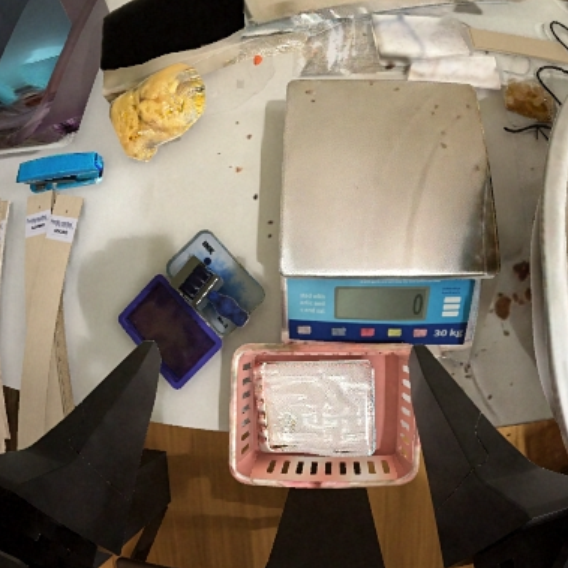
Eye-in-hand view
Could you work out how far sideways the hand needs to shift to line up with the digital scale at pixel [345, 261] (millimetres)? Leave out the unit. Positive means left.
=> -38
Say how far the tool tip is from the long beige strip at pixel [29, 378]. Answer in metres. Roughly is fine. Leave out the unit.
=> 0.42
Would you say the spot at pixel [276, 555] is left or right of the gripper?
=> left
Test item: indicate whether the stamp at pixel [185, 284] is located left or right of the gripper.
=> left
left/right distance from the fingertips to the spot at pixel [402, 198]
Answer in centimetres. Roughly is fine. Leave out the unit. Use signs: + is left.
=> -9
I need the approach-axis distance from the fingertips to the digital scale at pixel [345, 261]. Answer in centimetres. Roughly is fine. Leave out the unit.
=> 17
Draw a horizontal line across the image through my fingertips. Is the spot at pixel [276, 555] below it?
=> yes
